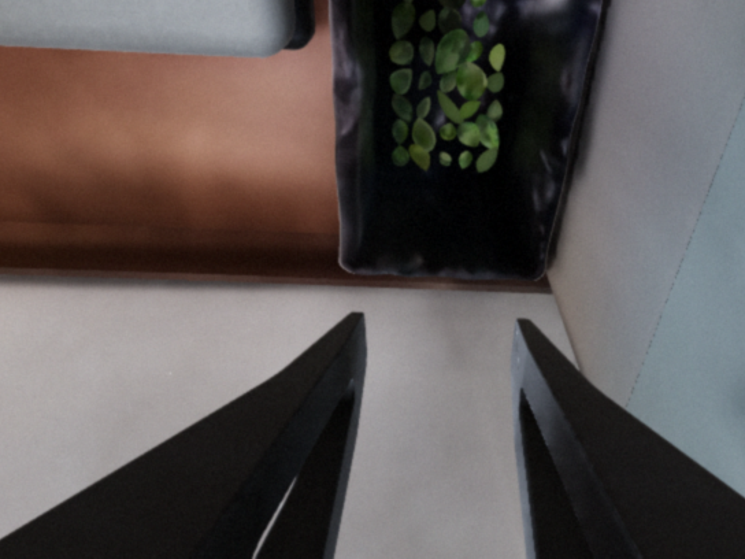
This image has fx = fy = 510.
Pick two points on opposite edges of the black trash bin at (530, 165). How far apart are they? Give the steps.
Actual size ≈ 20.4 cm
Edges: (331, 88), (580, 103)
Apparent size = √((580 − 331)² + (103 − 88)²) = 249 px
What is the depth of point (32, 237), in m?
0.824
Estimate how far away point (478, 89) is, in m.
0.556
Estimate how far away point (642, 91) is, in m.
0.330
